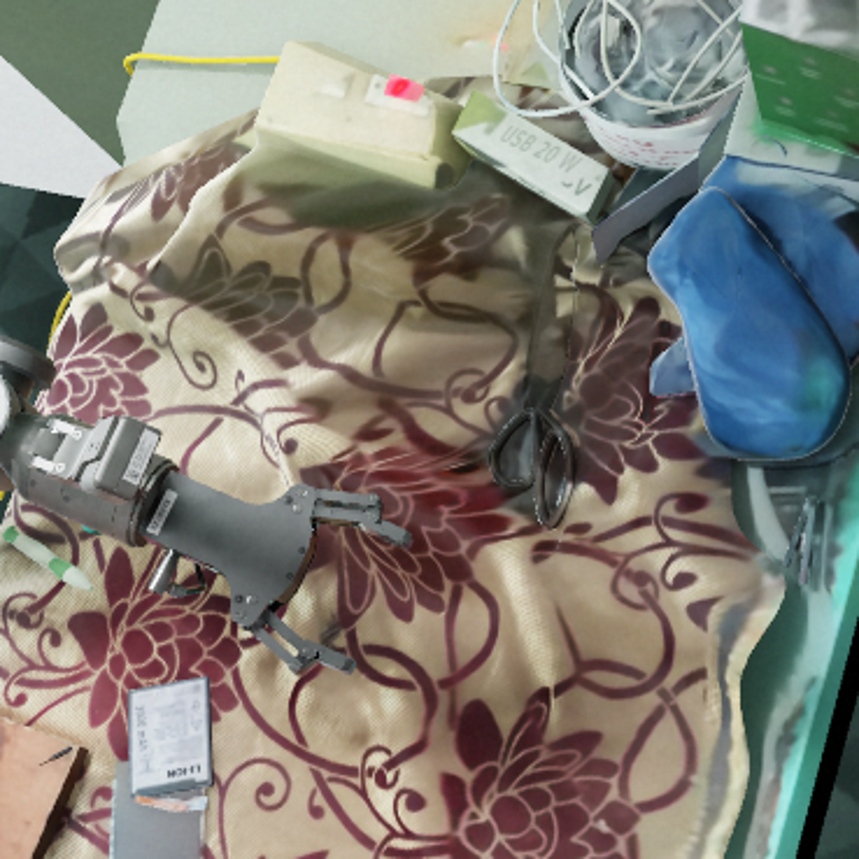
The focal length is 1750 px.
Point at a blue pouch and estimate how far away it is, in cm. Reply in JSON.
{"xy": [750, 289], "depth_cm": 112.8}
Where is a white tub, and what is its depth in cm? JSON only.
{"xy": [643, 82], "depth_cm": 121.4}
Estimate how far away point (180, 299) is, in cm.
132.3
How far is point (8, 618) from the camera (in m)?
1.297
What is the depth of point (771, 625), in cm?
112.4
